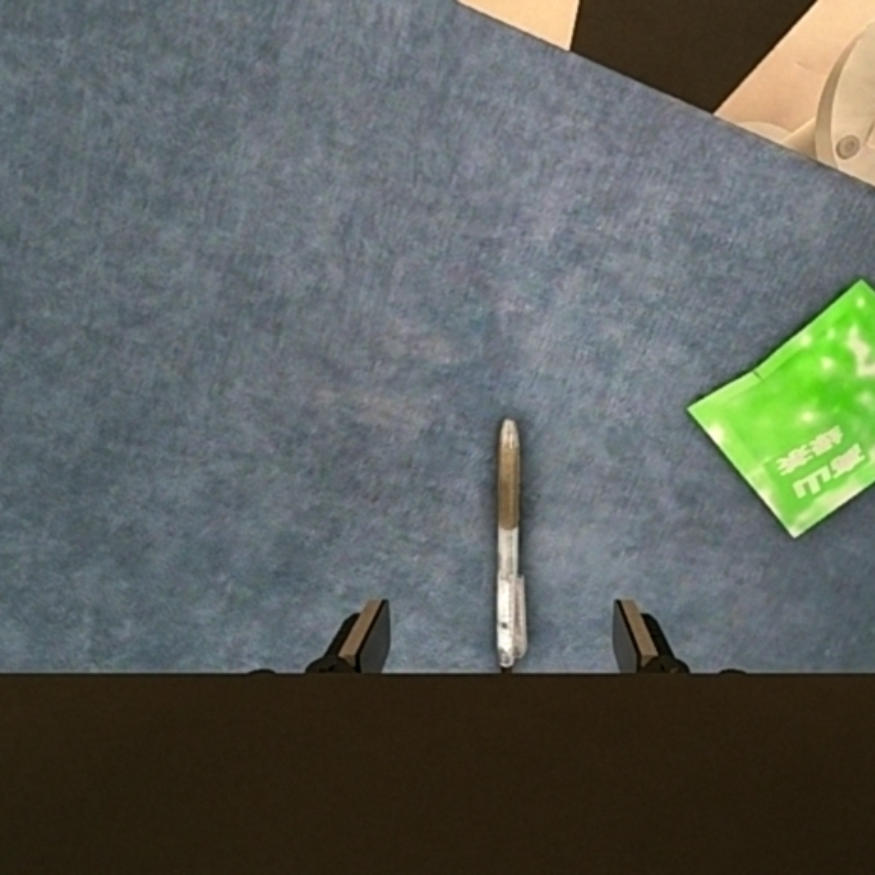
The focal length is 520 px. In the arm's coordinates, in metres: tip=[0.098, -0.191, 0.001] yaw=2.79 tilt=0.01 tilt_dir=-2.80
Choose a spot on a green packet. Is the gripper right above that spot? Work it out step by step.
Green packet: at (783, 439)
Where the gripper would land: (504, 552)
Gap right in the image ≈ 0.137 m
Gap up in the image ≈ 0.058 m
Image right, in the arm's axes = (cos(yaw), sin(yaw)) = (cos(2.79), sin(2.79)) = (-0.939, 0.344)
Image up, in the arm's axes = (-sin(yaw), cos(yaw)) = (-0.344, -0.939)
Move = gap right · image right + gap up · image up = 0.137 · (-0.939, 0.344) + 0.058 · (-0.344, -0.939) = (-0.149, -0.007) m
New position = tip + move = (0.098, -0.191) + (-0.149, -0.007) = (-0.051, -0.198) m
Length of the move = √((-0.149)² + (-0.007)²) = 0.149 m
Lined up (within 0.02 m)? 0.149 ≥ 0.02, so no
